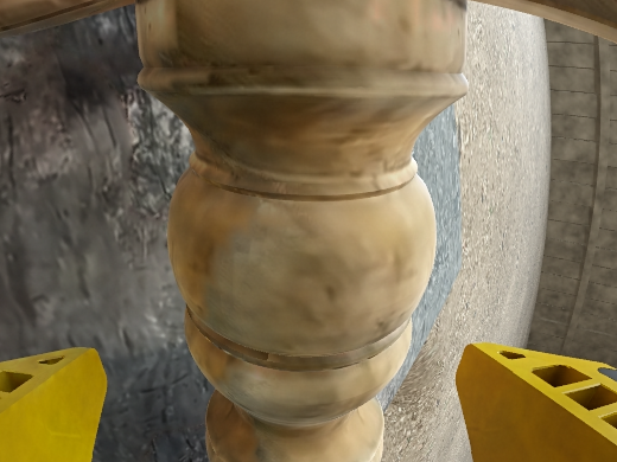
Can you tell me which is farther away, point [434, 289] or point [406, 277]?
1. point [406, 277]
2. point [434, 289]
2
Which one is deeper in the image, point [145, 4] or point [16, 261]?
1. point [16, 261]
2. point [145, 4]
1
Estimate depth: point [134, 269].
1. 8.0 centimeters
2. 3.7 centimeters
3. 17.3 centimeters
3
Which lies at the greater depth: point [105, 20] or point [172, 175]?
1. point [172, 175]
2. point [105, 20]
1
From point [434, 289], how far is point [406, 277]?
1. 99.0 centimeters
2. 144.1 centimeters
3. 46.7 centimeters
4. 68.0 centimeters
3
